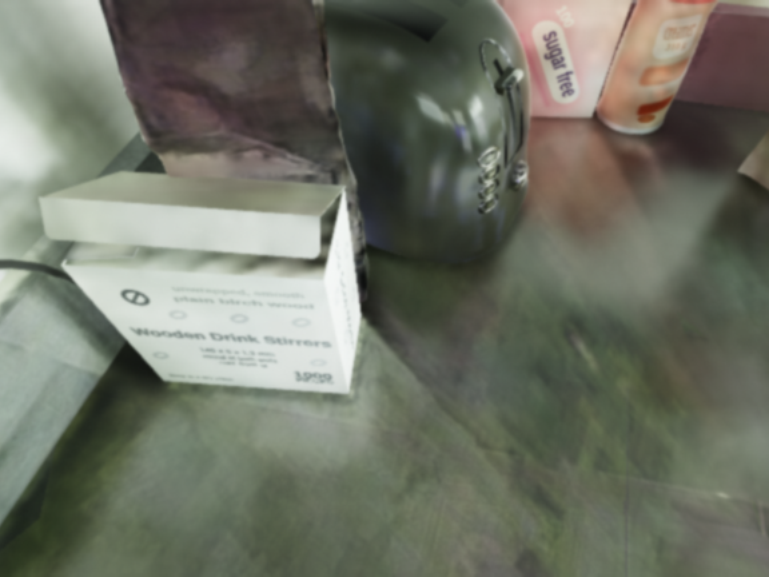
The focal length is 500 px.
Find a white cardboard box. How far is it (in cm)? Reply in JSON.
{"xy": [228, 278], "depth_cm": 26.7}
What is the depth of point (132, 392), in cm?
37.8
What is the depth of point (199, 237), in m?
0.25
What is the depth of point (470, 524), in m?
0.32
